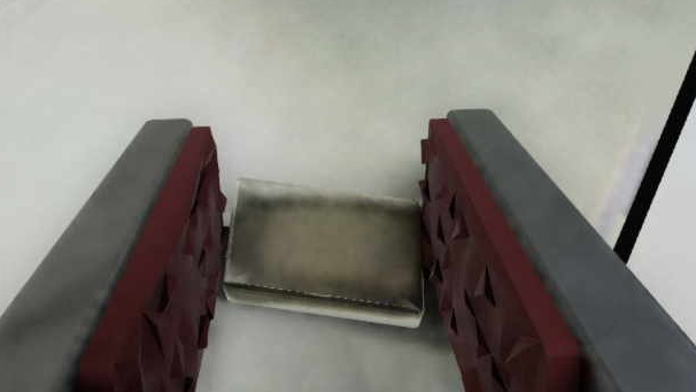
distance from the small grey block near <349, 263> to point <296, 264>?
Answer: 6 millimetres
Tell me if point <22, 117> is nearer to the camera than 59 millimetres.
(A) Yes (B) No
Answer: (B)
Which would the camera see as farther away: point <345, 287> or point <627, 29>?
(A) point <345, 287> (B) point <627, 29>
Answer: (B)
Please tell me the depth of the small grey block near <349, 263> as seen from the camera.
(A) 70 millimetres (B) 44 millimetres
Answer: (A)
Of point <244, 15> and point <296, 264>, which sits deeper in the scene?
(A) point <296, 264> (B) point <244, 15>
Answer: (B)
